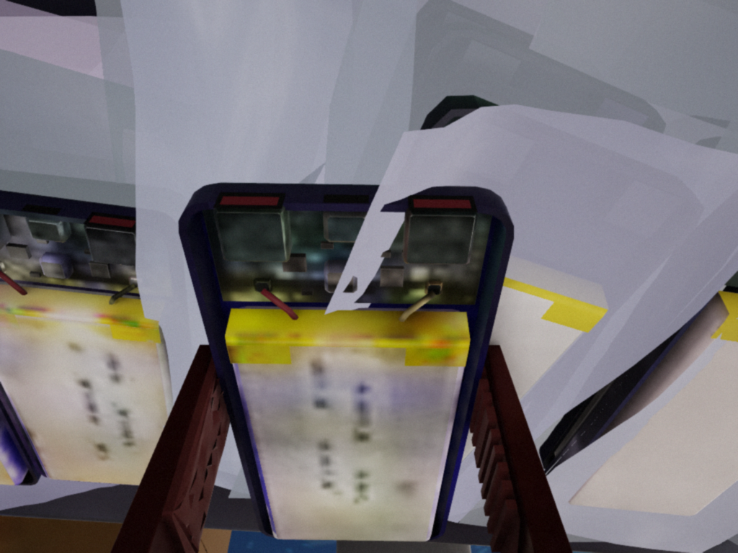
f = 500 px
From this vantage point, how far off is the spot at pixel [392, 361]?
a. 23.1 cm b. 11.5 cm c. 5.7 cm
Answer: b
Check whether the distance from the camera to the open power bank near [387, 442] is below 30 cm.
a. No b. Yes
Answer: b
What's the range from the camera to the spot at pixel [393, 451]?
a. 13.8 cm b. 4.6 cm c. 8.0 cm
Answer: a
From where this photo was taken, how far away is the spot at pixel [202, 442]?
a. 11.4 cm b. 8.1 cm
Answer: a
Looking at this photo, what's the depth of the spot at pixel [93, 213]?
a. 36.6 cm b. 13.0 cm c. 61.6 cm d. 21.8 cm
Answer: b
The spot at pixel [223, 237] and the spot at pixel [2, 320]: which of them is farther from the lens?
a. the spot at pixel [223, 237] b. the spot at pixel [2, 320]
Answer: b
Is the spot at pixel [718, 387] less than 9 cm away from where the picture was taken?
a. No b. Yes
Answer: a
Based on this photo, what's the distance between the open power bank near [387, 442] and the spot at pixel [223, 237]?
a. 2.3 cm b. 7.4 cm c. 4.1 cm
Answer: b
